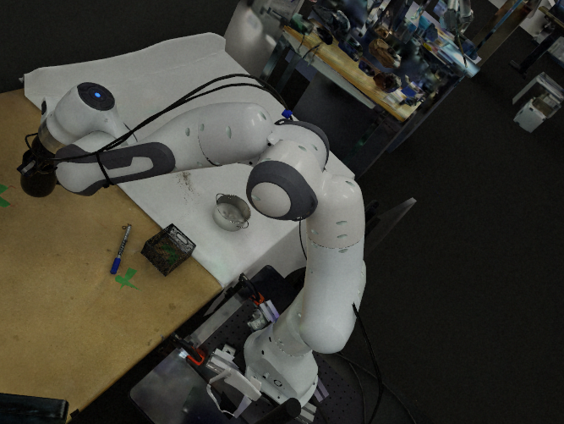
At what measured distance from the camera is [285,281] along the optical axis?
1.453 m

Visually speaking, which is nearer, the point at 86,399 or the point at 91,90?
the point at 91,90

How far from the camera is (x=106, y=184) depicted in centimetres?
80.7

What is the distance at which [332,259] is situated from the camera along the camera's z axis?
0.831 metres

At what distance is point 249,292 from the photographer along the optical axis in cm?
136.4

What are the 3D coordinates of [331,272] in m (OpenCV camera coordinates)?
(0.092, 0.114, 0.850)

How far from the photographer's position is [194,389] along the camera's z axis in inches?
43.85

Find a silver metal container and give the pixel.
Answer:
[229, 215]

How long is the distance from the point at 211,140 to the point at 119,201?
704 mm

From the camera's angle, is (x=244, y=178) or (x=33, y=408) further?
(x=244, y=178)

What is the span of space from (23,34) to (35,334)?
0.884 m

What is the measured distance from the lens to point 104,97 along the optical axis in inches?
34.25

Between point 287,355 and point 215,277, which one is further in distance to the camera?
point 215,277

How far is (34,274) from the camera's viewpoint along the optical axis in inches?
43.61

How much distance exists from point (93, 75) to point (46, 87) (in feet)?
0.559

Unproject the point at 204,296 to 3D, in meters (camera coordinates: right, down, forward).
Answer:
(-0.222, 0.242, 1.294)

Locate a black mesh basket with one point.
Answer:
[177,262]

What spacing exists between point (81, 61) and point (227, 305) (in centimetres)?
102.0

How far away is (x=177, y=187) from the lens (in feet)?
4.904
